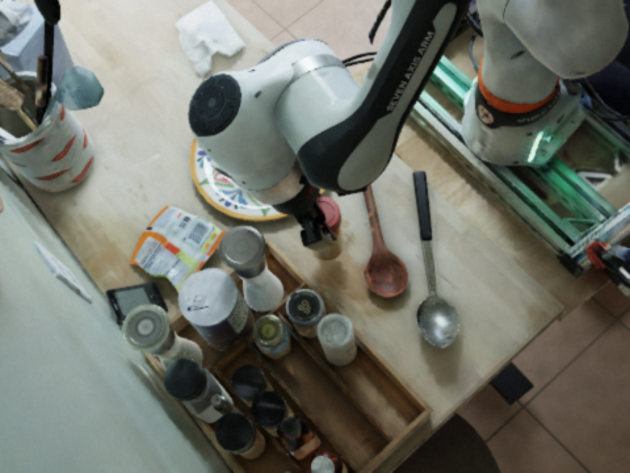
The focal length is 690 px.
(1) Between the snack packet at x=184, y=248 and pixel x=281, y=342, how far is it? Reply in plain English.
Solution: Roughly 24.6cm.
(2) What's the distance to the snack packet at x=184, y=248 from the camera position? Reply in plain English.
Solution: Depth: 112.7cm.
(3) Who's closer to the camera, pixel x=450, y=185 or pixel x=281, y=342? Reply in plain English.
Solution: The nearer one is pixel x=281, y=342.
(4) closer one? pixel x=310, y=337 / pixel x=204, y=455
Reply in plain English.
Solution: Looks like pixel x=204, y=455.
